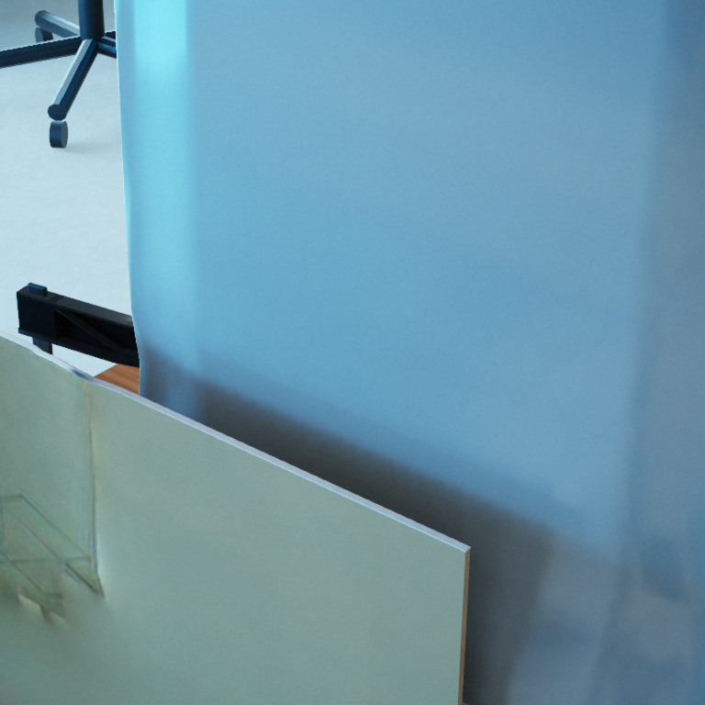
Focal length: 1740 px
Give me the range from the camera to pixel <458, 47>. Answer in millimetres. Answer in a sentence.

Pixel <458, 47> sits about 768 millimetres away.

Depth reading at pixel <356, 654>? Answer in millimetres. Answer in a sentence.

It's roughly 909 millimetres from the lens.

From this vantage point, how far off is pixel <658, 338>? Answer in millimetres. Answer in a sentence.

That's 759 millimetres.

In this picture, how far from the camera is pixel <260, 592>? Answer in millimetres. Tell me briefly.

Depth: 941 millimetres.

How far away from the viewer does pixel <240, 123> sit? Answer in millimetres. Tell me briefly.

Depth: 869 millimetres.

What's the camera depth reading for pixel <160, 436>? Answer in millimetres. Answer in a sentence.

Its depth is about 944 millimetres.

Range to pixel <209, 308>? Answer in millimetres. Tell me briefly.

Looks like 935 millimetres.

